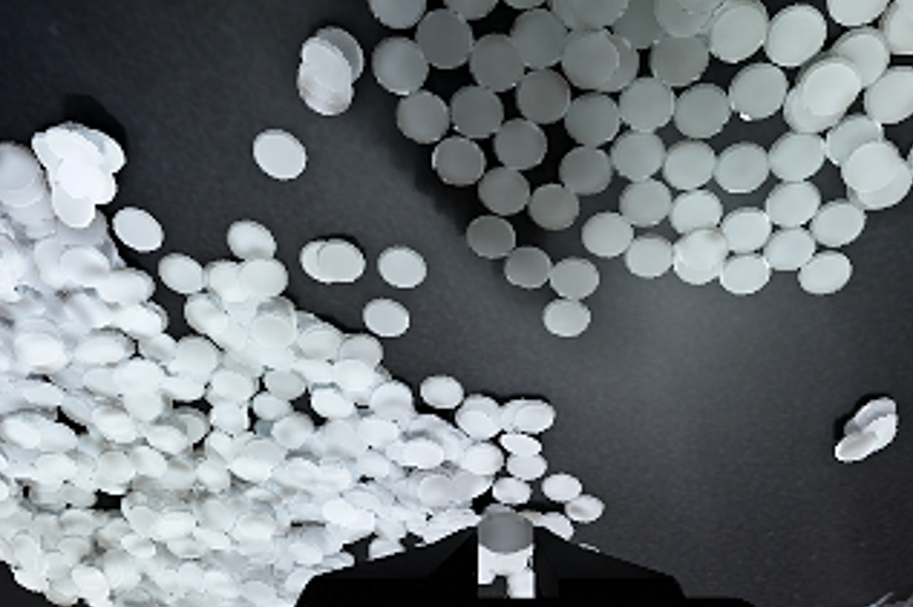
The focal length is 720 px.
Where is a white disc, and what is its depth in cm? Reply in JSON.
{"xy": [44, 533], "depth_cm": 31.2}
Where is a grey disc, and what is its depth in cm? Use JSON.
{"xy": [519, 527], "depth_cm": 18.1}
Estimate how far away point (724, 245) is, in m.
0.221
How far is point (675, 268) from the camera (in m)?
0.229
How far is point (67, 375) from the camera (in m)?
0.271
